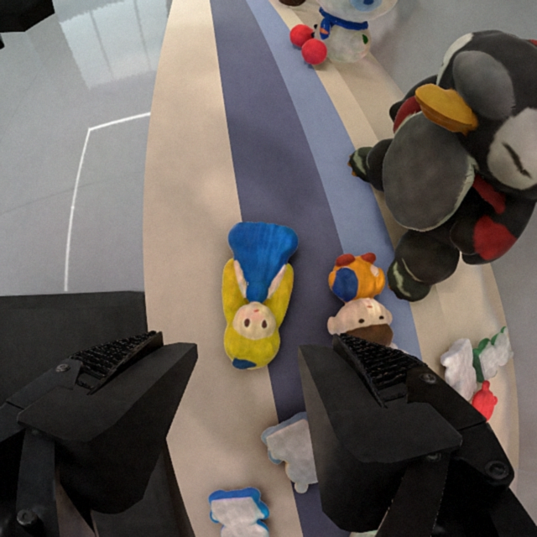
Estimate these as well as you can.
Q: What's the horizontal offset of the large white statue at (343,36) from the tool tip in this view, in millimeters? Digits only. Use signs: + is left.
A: -105
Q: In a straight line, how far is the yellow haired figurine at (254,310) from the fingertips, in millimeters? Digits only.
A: 41
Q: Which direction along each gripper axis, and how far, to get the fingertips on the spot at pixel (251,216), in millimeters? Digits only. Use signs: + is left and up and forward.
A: [4, 69, 98]
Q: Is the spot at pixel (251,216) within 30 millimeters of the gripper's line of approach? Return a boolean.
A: False
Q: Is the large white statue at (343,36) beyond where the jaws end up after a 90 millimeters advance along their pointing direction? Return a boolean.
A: True
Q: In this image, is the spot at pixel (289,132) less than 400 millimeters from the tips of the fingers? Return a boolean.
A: True
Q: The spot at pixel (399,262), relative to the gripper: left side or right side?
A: right
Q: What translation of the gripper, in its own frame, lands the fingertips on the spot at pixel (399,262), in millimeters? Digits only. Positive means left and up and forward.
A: [-114, 34, 79]
